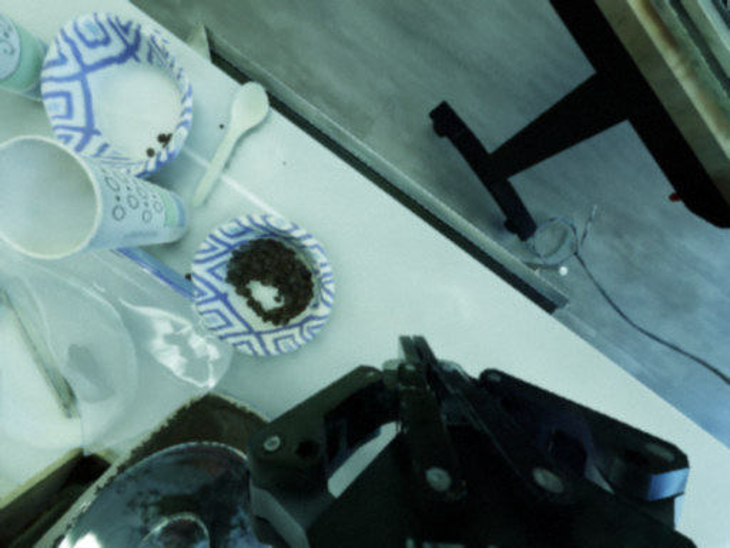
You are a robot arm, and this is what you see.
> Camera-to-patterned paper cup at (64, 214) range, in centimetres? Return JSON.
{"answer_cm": 23.3}
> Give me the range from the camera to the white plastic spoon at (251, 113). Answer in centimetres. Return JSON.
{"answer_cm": 28.3}
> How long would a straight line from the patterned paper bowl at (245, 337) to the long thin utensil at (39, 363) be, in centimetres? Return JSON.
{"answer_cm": 26.1}
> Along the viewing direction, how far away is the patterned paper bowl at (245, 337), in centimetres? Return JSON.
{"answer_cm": 28.7}
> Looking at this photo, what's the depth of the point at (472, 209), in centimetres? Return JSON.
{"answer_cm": 112.4}
